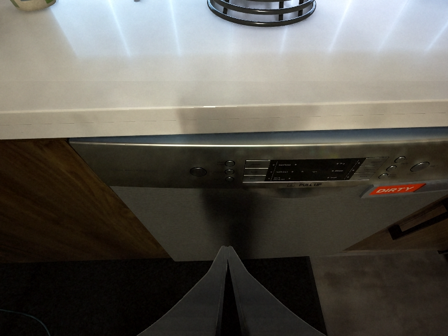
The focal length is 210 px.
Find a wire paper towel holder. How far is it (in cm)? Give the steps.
Position in the image: (240, 21)
Endpoints: (213, 13), (313, 13)
Size in pixels = 313 - 213 = 100 px
Actual size ≈ 14.4 cm
Distance from the camera = focal length × actual size / size in pixels = 210 × 14.4 / 100 = 30.2 cm
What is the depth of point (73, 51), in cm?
26.3
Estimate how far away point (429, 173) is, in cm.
31.0
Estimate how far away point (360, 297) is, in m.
0.861
